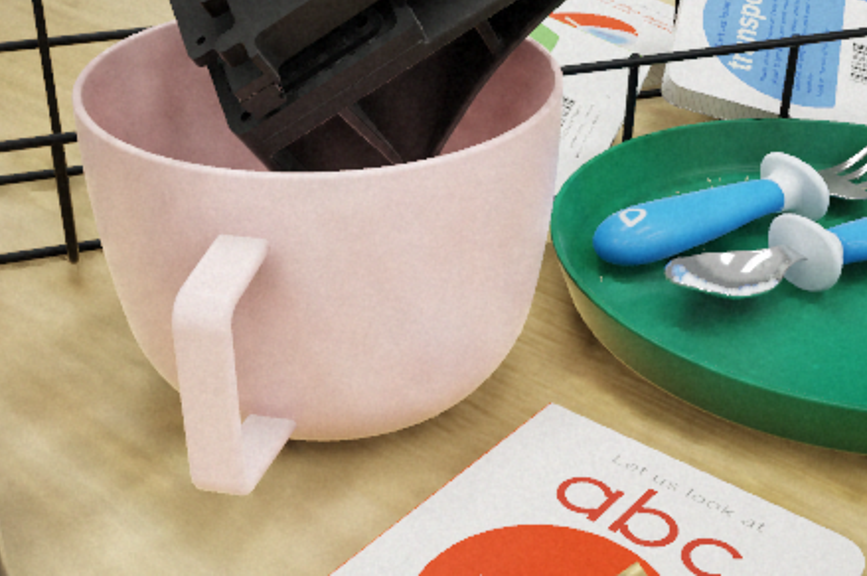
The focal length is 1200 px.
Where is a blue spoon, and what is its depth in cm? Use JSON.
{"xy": [790, 249], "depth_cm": 37.5}
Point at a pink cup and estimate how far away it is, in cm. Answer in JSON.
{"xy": [265, 257], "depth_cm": 26.9}
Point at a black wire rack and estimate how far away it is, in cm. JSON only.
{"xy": [54, 139], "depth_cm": 36.6}
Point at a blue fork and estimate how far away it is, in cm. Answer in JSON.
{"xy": [652, 225], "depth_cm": 38.4}
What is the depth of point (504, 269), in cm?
29.5
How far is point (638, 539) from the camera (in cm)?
26.9
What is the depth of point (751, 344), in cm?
35.2
